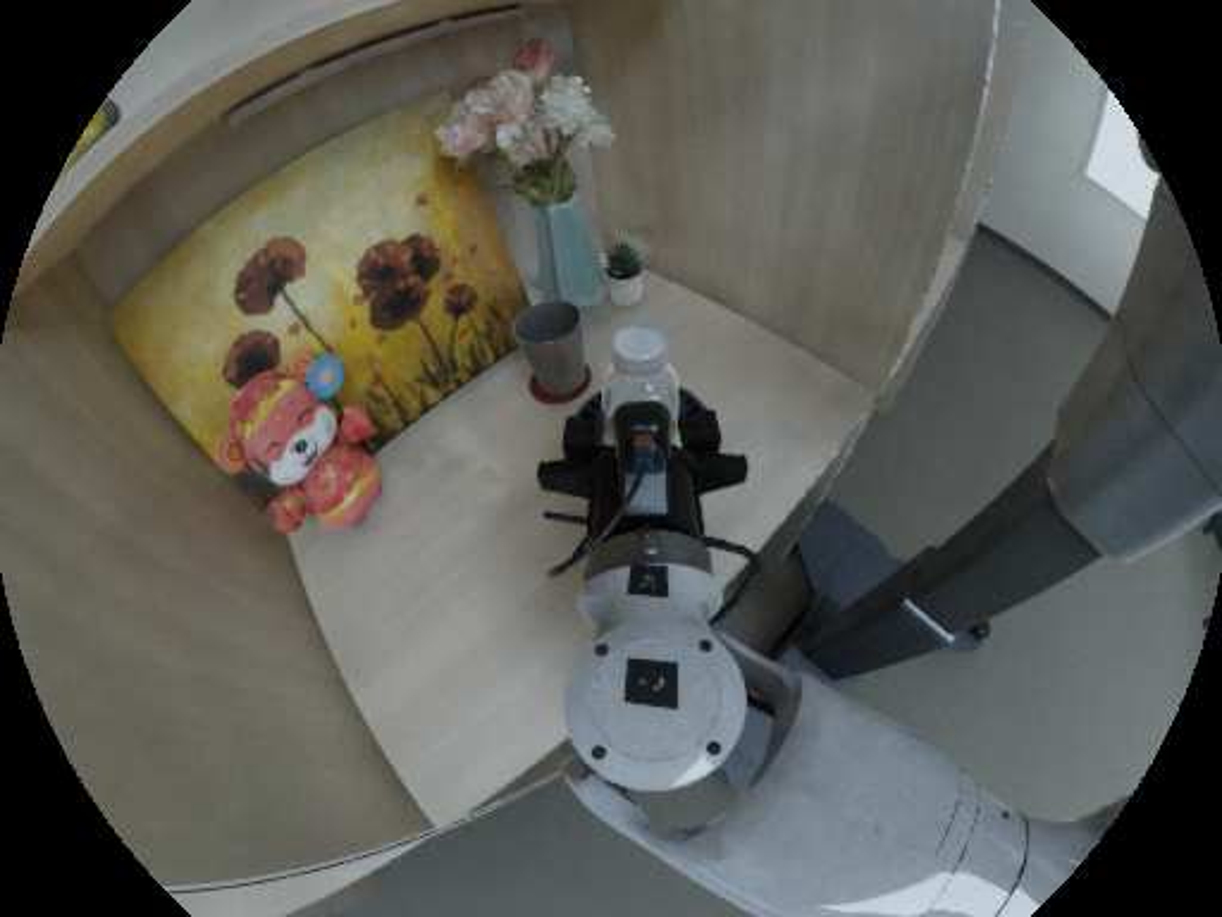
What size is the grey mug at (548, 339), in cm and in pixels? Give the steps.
Actual span ≈ 12.4 cm
Edge pixels: (548, 300), (548, 394)
Span in pixels = 394 − 300 = 94 px
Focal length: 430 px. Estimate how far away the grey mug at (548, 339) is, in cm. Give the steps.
Distance from the camera = focal length × actual span ÷ span in pixels = 430 × 12.4 ÷ 94 = 56.7 cm
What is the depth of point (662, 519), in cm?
23.4
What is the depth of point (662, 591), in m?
0.193
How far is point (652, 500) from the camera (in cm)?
23.1
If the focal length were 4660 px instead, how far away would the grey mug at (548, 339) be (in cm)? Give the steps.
Distance from the camera = focal length × actual span ÷ span in pixels = 4660 × 12.4 ÷ 94 = 614.7 cm
